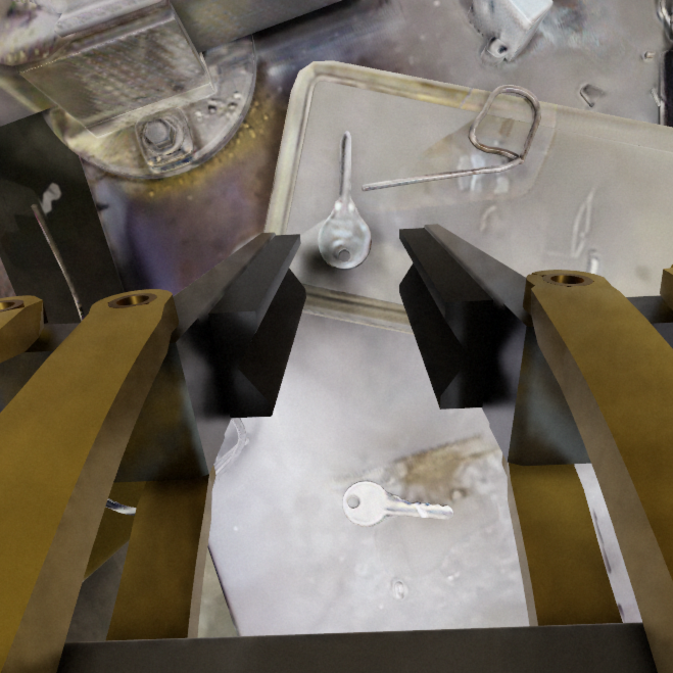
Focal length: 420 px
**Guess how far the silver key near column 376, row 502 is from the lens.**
Maybe 20.3 cm.

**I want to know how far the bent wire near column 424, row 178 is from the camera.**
It's roughly 16.8 cm from the lens.

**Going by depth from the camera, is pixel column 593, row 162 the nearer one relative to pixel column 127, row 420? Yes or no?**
No.

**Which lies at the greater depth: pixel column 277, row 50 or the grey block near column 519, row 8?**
Pixel column 277, row 50 is deeper.

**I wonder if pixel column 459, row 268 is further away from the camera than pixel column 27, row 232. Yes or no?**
No.

